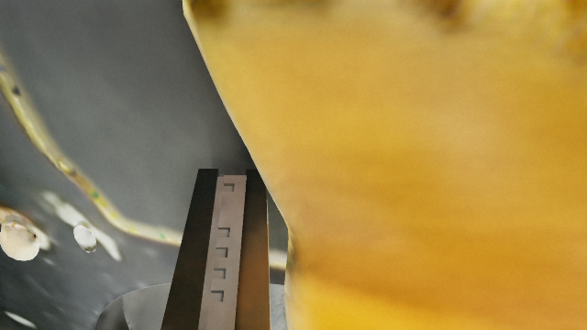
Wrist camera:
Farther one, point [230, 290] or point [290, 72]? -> point [230, 290]
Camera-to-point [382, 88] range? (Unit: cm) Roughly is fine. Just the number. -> 6
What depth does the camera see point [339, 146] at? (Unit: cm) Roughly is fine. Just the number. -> 7
